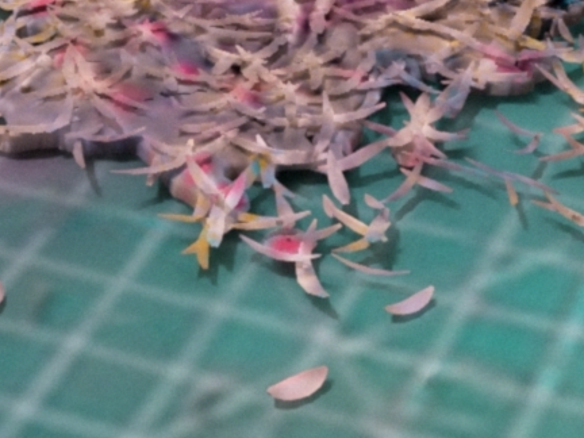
<question>I want to know how far the spot at (265, 225) is from the spot at (429, 142). [millimetres]</question>
<answer>27</answer>
<question>Estimate how far the spot at (47, 307) lies from the spot at (47, 180) in the physical scene. [millimetres]</question>
<answer>26</answer>
<question>how far is the spot at (480, 108) from the spot at (68, 80) in real life
[millimetres]</question>
<answer>54</answer>
<question>Estimate how far from the lens the spot at (429, 142) is. [millimetres]</question>
<answer>308</answer>
